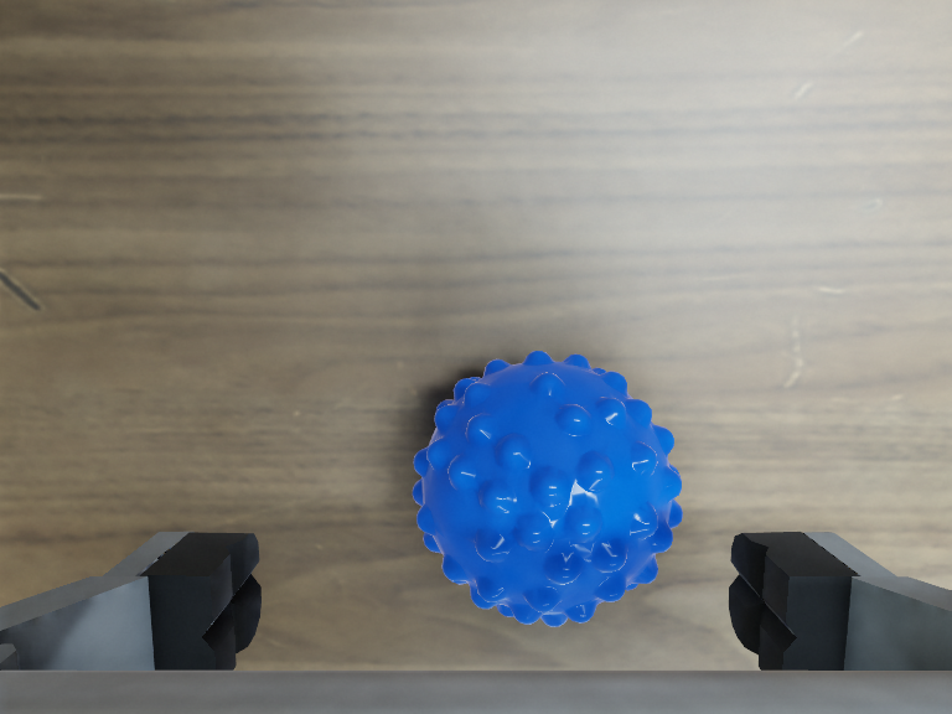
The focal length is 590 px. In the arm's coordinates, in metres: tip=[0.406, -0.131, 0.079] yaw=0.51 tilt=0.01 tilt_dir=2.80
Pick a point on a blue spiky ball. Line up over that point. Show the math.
Blue spiky ball: pixel (546, 438)
Going straight down, the gripper lands at: (492, 528)
Error right in the image ≈ 0.010 m
Error up in the image ≈ 0.017 m
Image right, in the arm's axes = (cos(yaw), sin(yaw)) = (cos(0.51), sin(0.51)) = (0.873, 0.488)
Image up, in the arm's axes = (-sin(yaw), cos(yaw)) = (-0.488, 0.873)
Move = error right × image right + error up × image up = 0.010 × (0.873, 0.488) + 0.017 × (-0.488, 0.873) = (0.000, 0.020) m
New position = tip + move = (0.406, -0.131) + (0.000, 0.020) = (0.406, -0.111) m
Distance to move = √(0.000² + 0.020²) = 0.02000 m
Lined up to begin with (within 0.02 m)? 0.02000 ≥ 0.02, so no
